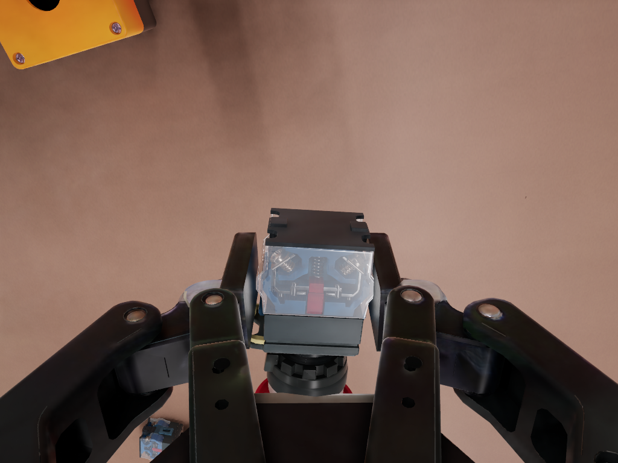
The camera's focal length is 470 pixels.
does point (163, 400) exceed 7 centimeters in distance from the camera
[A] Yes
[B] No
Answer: A
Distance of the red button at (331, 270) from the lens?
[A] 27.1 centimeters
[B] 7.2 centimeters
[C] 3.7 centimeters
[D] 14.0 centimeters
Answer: D
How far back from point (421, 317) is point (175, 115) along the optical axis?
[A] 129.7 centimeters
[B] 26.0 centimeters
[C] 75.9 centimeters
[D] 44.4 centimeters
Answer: B
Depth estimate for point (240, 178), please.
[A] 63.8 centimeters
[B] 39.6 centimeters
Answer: B
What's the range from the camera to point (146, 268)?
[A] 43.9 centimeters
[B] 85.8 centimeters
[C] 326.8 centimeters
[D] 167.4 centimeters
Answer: A
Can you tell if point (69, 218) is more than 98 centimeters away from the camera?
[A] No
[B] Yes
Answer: A
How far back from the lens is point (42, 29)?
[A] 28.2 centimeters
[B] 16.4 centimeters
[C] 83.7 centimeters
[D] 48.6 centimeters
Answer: A
